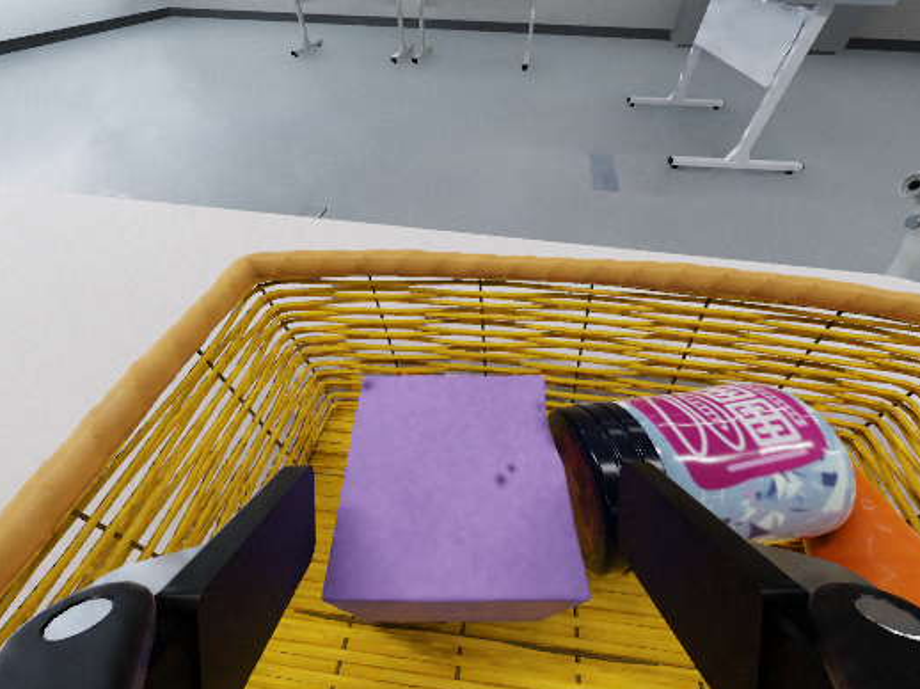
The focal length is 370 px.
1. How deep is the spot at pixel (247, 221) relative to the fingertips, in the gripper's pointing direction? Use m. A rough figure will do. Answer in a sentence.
Looking down the gripper's axis, the fingertips are behind the spot at pixel (247, 221) by 0.21 m.
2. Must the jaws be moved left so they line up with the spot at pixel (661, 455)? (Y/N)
N.
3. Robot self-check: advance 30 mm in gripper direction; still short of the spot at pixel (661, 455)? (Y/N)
N.
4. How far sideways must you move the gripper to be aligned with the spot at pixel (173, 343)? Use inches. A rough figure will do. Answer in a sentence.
I need to move sideways to line up with the spot at pixel (173, 343), and the move is 4 in left.
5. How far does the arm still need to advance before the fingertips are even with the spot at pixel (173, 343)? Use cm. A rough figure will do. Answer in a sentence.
The remaining forward travel before the fingers are even with the spot at pixel (173, 343) is 3 cm.
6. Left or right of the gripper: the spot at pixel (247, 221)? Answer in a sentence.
The spot at pixel (247, 221) is positioned to the gripper's left.
